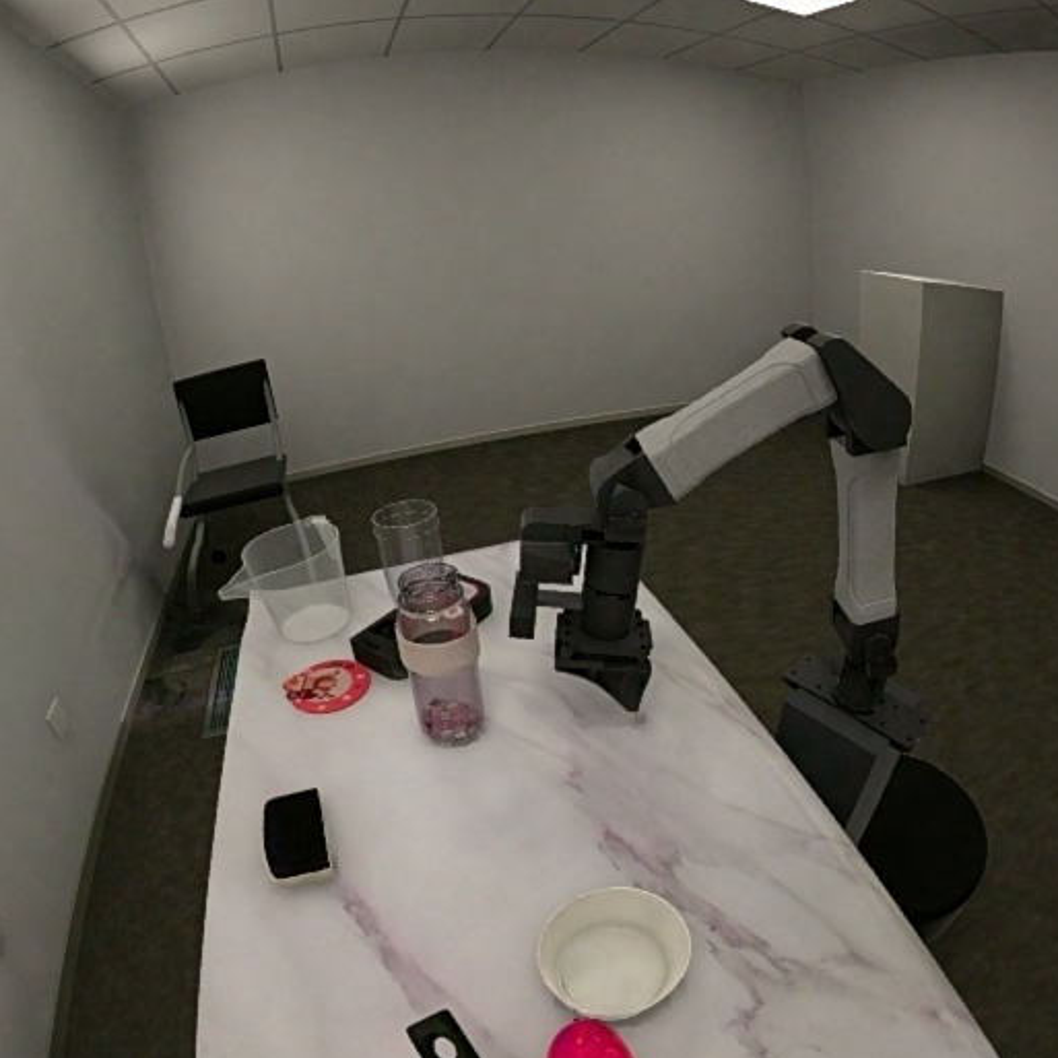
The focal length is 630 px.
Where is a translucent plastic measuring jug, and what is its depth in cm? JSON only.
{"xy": [308, 564], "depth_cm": 85.9}
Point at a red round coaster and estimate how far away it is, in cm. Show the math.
Position in the image: (318, 679)
Opposite edges: (291, 702), (369, 671)
Size in pixels = √((369 - 291)² + (702 - 671)²) = 84 px
Actual size ≈ 11.5 cm
Depth = focal length · actual size / size in pixels = 630 · 11.5 / 84 = 86.2 cm
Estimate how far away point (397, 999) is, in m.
0.45
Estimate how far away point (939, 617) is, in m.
1.82
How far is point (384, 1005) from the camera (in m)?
0.45
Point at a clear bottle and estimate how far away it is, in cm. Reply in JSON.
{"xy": [430, 594], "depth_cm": 61.9}
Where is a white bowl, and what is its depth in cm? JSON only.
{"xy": [619, 972], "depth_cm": 44.5}
